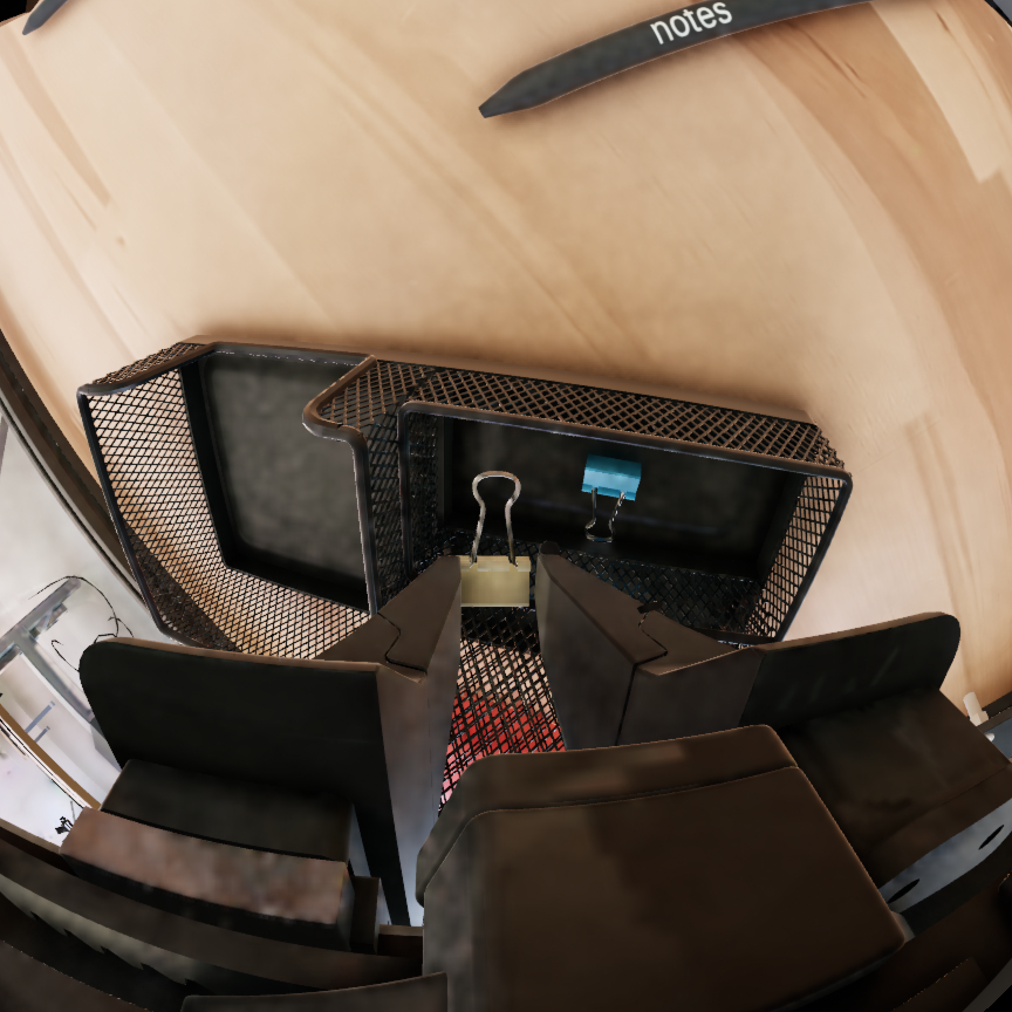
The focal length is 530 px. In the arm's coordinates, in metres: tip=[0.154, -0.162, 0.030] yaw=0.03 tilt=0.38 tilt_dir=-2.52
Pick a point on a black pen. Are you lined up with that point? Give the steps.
Black pen: pixel (648, 34)
Going straight down, the gripper lands at: (535, 466)
Error right in the picture ≈ 0.019 m
Error up in the picture ≈ 0.115 m
Picture right, in the arm's axes = (cos(yaw), sin(yaw)) = (cos(0.03), sin(0.03)) = (1.000, 0.030)
Picture up, in the arm's axes = (-sin(yaw), cos(yaw)) = (-0.030, 1.000)
Move = error right · picture right + error up · picture up = 0.019 · (1.000, 0.030) + 0.115 · (-0.030, 1.000) = (0.016, 0.116) m
New position = tip + move = (0.154, -0.162) + (0.016, 0.116) = (0.170, -0.046) m
Length of the move = √(0.016² + 0.116²) = 0.117 m
Lined up (within 0.02 m)? 0.117 ≥ 0.02, so no
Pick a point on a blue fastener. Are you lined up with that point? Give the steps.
Blue fastener: pixel (602, 467)
Going straight down, the gripper lands at: (535, 466)
Error right in the picture ≈ 0.019 m
Error up in the picture ≈ 0.005 m
Picture right, in the arm's axes = (cos(yaw), sin(yaw)) = (cos(0.03), sin(0.03)) = (1.000, 0.030)
Picture up, in the arm's axes = (-sin(yaw), cos(yaw)) = (-0.030, 1.000)
Move = error right · picture right + error up · picture up = 0.019 · (1.000, 0.030) + 0.005 · (-0.030, 1.000) = (0.019, 0.006) m
New position = tip + move = (0.154, -0.162) + (0.019, 0.006) = (0.173, -0.156) m
Length of the move = √(0.019² + 0.006²) = 0.01992 m
Lined up (within 0.02 m)? 0.01992 < 0.02, so yes
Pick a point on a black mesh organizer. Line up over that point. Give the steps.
Black mesh organizer: pixel (281, 477)
Going straight down, the gripper lands at: (535, 466)
Error right in the picture ≈ -0.091 m
Error up in the picture ≈ -0.023 m
Picture right, in the arm's axes = (cos(yaw), sin(yaw)) = (cos(0.03), sin(0.03)) = (1.000, 0.030)
Picture up, in the arm's axes = (-sin(yaw), cos(yaw)) = (-0.030, 1.000)
Move = error right · picture right + error up · picture up = -0.091 · (1.000, 0.030) + (-0.023) · (-0.030, 1.000) = (-0.090, -0.026) m
New position = tip + move = (0.154, -0.162) + (-0.090, -0.026) = (0.064, -0.188) m
Length of the move = √((-0.090)² + (-0.026)²) = 0.094 m
Lined up to begin with (within 0.02 m)? 0.094 ≥ 0.02, so no
